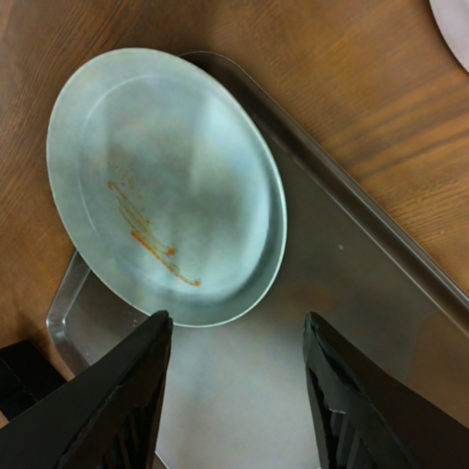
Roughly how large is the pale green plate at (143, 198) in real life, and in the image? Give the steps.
Actual size ~ 18.5 cm
Edge pixels: (84, 64), (248, 310)
Size in pixels = sqrt((248 - 84)**2 + (310 - 64)**2) = 296 px
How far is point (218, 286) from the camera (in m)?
0.221
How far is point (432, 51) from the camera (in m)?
0.126
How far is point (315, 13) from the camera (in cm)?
14.3
